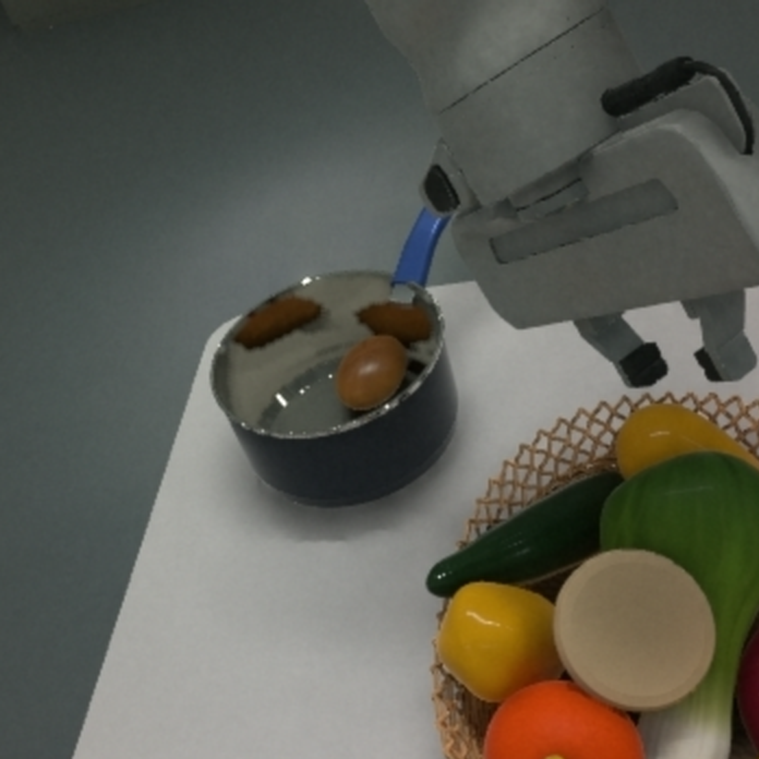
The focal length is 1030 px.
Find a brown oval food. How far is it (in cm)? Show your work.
Pixel: (387, 363)
Edge pixels: (342, 401), (401, 342)
Apparent size = sqrt((401 - 342)^2 + (401 - 342)^2) = 83 px
Real size ≈ 6.5 cm
Depth = focal length * real size / apparent size = 1030 * 6.5 / 83 = 80.7 cm
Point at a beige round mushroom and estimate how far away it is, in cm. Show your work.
Pixel: (642, 598)
Edge pixels: (554, 630), (715, 630)
Apparent size = 715 - 554 = 161 px
Real size ≈ 7.8 cm
Depth = focal length * real size / apparent size = 1030 * 7.8 / 161 = 49.9 cm
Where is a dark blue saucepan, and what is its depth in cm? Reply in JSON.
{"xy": [275, 408], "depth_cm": 81.4}
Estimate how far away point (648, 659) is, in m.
0.501
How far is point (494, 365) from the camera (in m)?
0.785
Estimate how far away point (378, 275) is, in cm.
75.9
